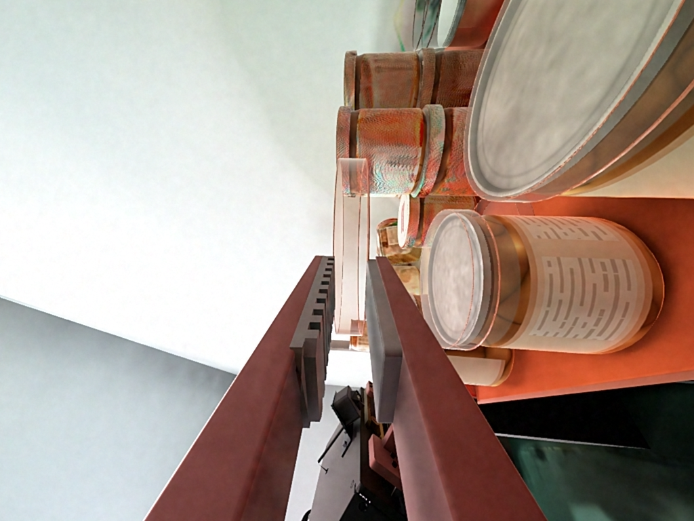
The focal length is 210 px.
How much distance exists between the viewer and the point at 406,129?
0.605ft

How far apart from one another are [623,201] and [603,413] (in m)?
1.02

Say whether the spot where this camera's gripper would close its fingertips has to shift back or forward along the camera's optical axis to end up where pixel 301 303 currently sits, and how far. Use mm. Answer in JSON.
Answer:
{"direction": "back", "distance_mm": 30}

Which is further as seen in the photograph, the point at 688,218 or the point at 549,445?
the point at 549,445

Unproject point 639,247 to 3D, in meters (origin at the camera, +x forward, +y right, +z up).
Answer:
(0.096, 0.135, 0.006)

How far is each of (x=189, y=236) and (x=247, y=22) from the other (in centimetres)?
83.6

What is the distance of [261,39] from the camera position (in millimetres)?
416

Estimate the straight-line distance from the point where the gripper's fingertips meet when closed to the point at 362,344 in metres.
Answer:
0.54

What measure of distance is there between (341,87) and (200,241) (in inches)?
35.09

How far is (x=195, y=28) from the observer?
412 millimetres

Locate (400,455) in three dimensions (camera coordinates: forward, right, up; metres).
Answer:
(0.033, 0.009, -0.031)

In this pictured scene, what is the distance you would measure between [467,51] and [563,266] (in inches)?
10.12

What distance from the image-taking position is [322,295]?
46 mm

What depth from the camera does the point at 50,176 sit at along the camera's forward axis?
2.408 ft

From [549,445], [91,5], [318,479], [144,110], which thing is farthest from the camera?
[549,445]

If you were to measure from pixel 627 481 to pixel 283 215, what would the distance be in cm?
144.0

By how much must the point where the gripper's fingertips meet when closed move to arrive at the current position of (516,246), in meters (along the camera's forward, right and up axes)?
(0.026, 0.080, 0.014)

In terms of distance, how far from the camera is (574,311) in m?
0.09

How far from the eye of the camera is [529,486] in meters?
1.02

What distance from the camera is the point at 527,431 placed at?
0.64 metres

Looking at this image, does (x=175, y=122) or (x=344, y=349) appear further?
(x=344, y=349)

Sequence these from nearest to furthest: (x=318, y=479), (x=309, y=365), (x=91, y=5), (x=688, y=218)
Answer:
(x=309, y=365), (x=688, y=218), (x=318, y=479), (x=91, y=5)

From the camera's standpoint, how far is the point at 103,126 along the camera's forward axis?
58.0cm

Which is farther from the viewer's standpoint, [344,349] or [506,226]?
[344,349]

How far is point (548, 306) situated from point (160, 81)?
0.79m

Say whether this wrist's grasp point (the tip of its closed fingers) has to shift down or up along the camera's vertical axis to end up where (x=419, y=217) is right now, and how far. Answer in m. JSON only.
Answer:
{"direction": "up", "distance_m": 0.061}

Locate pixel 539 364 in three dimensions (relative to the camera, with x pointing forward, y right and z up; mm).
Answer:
(158, 147, -79)
